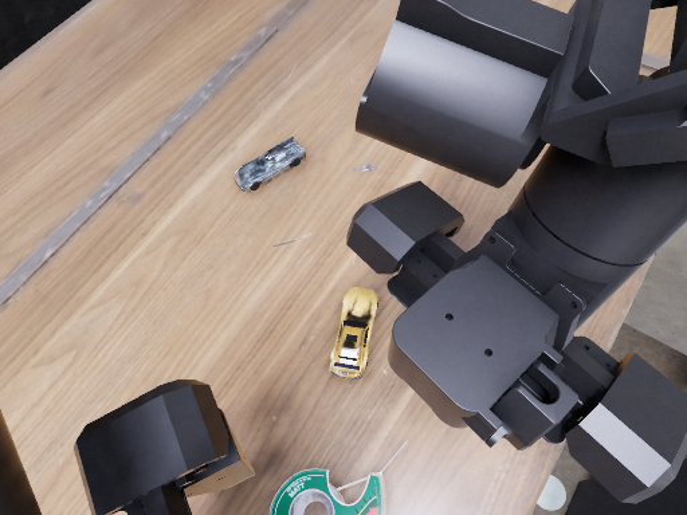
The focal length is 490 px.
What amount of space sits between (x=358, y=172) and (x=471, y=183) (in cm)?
10.9

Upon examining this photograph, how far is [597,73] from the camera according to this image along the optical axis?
0.135 metres

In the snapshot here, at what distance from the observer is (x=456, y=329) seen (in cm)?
19.4

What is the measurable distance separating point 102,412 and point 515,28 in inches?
15.69

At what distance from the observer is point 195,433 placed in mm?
208

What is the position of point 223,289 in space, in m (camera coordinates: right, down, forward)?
(-0.107, 0.028, 0.439)

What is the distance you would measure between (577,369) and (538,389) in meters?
0.045

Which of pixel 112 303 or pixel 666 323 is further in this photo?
pixel 666 323

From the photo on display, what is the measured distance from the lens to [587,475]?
111.8 centimetres

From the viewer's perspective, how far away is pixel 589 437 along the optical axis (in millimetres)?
210

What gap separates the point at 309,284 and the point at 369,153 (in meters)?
0.155

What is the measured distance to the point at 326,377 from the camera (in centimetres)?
39.4

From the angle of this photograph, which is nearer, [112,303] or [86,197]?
[112,303]

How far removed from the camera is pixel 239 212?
0.477 metres

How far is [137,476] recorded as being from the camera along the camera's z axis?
0.203 metres

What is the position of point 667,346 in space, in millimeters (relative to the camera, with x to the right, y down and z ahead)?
(815, 224, 1237)

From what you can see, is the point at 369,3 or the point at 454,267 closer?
the point at 454,267
